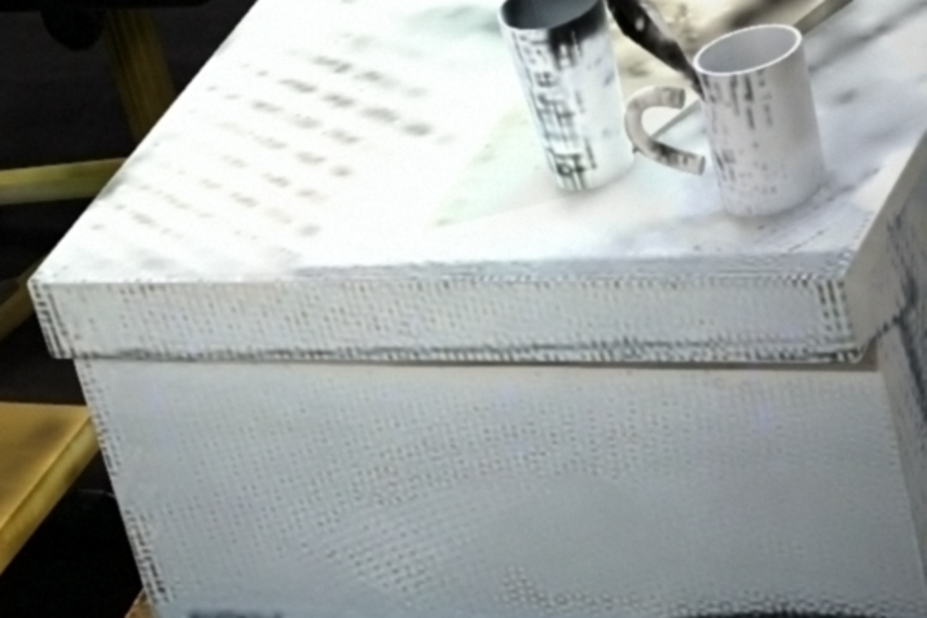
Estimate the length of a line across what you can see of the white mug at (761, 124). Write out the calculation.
True size ~ 9.7 cm
Edges: (743, 29), (779, 212)
Size in pixels = sqrt((779 - 743)**2 + (212 - 29)**2) = 187 px
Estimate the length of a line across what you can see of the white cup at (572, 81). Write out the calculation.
True size ~ 5.1 cm
Edges: (523, 98), (616, 67)
Size in pixels = sqrt((616 - 523)**2 + (98 - 67)**2) = 98 px
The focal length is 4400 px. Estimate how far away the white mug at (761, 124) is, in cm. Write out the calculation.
Depth = focal length * true size / size in pixels = 4400 * 9.7 / 187 = 228.2 cm
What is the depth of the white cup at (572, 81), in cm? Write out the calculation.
Depth = focal length * true size / size in pixels = 4400 * 5.1 / 98 = 229.0 cm
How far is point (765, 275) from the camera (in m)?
2.198
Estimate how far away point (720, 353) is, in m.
2.233
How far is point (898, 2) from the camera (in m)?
2.415
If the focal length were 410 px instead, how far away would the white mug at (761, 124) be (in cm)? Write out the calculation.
Depth = focal length * true size / size in pixels = 410 * 9.7 / 187 = 21.3 cm
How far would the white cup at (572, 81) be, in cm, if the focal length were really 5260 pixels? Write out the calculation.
Depth = focal length * true size / size in pixels = 5260 * 5.1 / 98 = 273.7 cm
